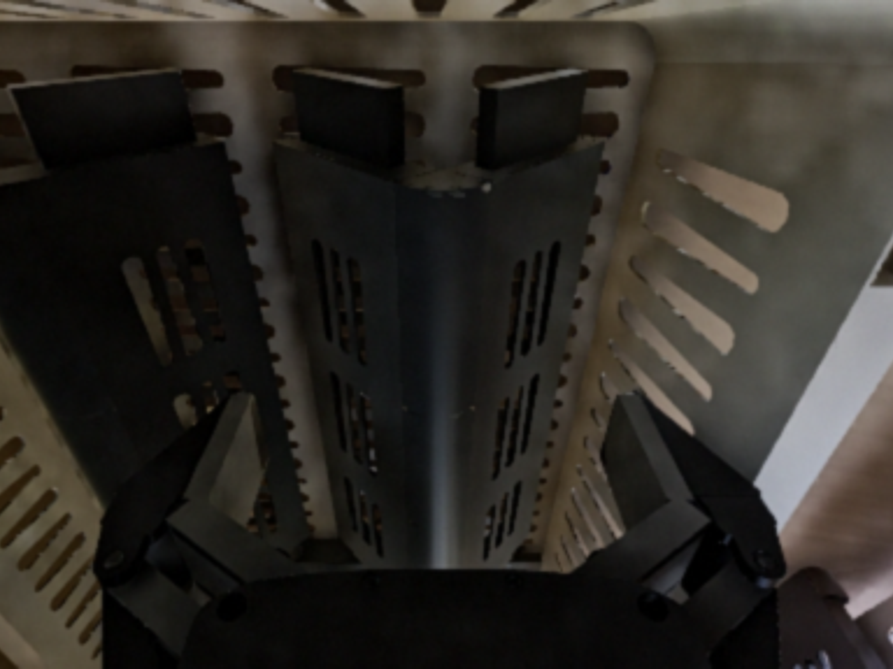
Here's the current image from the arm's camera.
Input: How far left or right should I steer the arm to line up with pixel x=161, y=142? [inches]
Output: Seen from the wrist camera, pixel x=161, y=142 is offset from the fingertips by 2.9 inches left.
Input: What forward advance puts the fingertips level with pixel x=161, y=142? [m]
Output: The axial distance from the jaws to pixel x=161, y=142 is 0.006 meters.
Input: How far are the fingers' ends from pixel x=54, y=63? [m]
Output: The gap between the jaw tips and pixel x=54, y=63 is about 0.142 meters.
